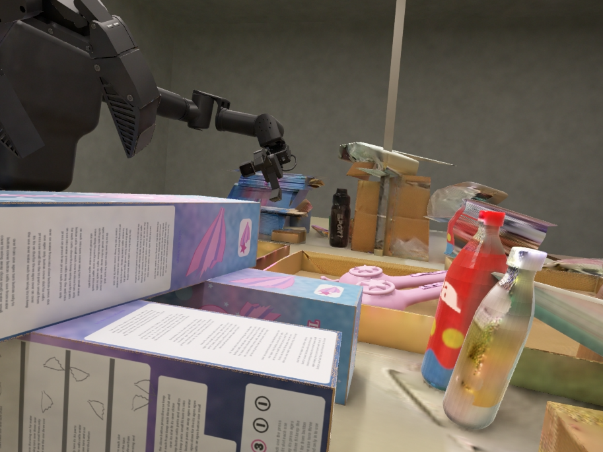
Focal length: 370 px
From the camera, how far is the point at x=117, y=26 in inches? Answer: 9.8 inches
What's the camera's distance to the toy wand box @ x=179, y=241 in inches? Answer: 13.9 inches
how much deeper in the frame is the point at x=65, y=197 than the point at x=30, y=404
Report lengths in inches. Answer: 1.6 inches
farther from camera: the point at x=469, y=275 or the point at x=53, y=284? Answer: the point at x=469, y=275
Find the depth of the point at x=426, y=238. Report lengths in inches. Answer: 49.4 inches
Quick one: depth of the point at x=268, y=280 in inches? Answer: 16.6 inches
